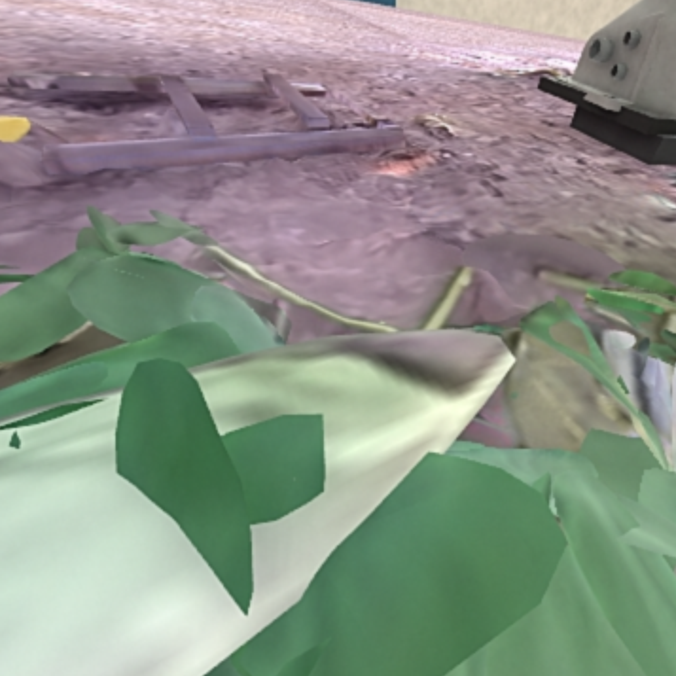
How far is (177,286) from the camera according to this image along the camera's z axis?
161 millimetres

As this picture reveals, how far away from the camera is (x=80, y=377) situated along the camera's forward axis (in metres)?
0.11

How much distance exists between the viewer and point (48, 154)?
0.999 ft

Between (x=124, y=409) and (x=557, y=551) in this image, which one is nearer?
(x=557, y=551)

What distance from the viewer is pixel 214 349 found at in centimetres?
12.4

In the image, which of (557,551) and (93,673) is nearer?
(557,551)

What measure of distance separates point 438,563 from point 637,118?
1.520 feet

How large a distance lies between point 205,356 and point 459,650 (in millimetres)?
102

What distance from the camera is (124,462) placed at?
7.2 centimetres

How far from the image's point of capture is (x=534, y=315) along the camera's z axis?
15.6 centimetres

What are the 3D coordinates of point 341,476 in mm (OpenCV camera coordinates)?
(4, 25, 69)

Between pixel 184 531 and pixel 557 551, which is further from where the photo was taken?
pixel 184 531

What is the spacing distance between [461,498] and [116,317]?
0.12m

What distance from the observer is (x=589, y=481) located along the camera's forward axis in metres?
0.07

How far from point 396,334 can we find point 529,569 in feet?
0.23

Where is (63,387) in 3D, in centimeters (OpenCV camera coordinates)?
(-5.6, 1.0, 10.7)

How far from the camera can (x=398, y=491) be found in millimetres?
65

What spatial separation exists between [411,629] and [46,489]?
61mm

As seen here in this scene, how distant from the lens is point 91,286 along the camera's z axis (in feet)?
0.48

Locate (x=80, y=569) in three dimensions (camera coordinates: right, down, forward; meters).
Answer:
(-0.032, 0.032, 0.067)

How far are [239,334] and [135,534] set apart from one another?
0.08 metres
